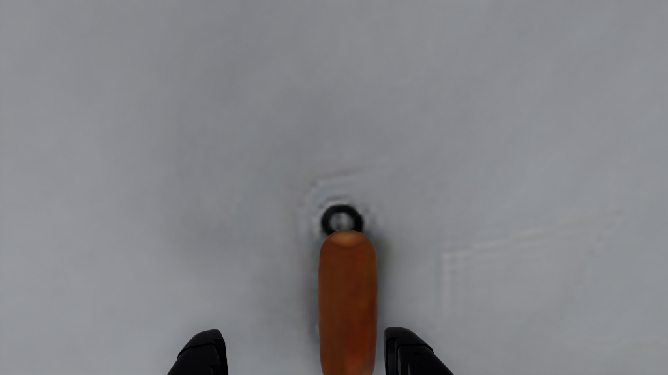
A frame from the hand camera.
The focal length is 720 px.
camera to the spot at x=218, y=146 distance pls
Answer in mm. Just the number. 179
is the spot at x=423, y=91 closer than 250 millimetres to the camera Yes.
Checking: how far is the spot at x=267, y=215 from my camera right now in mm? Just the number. 186
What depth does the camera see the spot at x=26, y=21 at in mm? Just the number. 169
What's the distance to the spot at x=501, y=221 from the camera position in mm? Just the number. 183
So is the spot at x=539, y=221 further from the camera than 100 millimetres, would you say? Yes.
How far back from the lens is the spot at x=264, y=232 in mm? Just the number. 189
